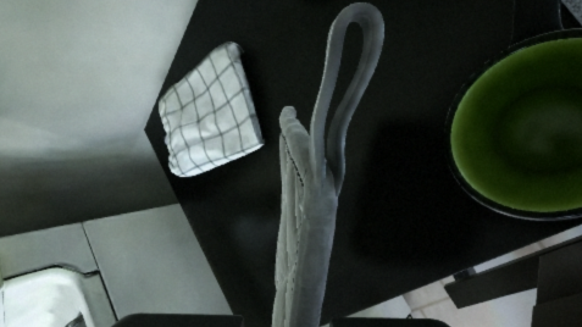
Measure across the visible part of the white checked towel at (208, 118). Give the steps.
Physical span ≈ 15.0 cm
Opposite edges: (196, 66), (219, 165)
Span in the image = √((219 − 196)² + (165 − 66)²) = 102 px
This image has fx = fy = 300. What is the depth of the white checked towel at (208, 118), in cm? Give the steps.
Depth = focal length × physical span ÷ span in the image = 300 × 15.0 ÷ 102 = 44.1 cm
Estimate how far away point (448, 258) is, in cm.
28.6
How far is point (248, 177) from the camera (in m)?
0.45
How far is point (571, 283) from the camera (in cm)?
52.5
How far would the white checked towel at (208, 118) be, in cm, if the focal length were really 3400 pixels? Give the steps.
Depth = focal length × physical span ÷ span in the image = 3400 × 15.0 ÷ 102 = 500.0 cm
